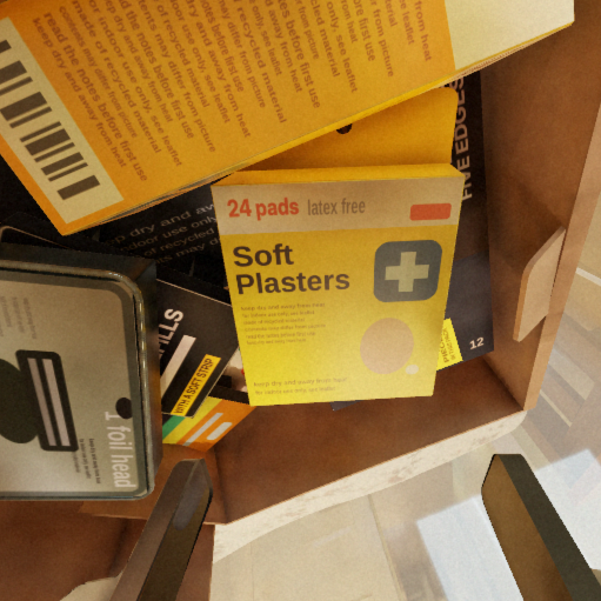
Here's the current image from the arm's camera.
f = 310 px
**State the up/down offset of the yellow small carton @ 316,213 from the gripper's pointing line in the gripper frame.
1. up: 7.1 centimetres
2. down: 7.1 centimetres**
1

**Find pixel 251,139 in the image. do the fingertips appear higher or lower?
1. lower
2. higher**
1

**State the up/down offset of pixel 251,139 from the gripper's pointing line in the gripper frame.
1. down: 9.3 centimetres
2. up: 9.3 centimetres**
2

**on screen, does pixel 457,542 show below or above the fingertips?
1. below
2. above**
1

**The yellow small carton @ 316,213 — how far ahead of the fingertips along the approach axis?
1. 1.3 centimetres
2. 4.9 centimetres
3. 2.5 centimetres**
3

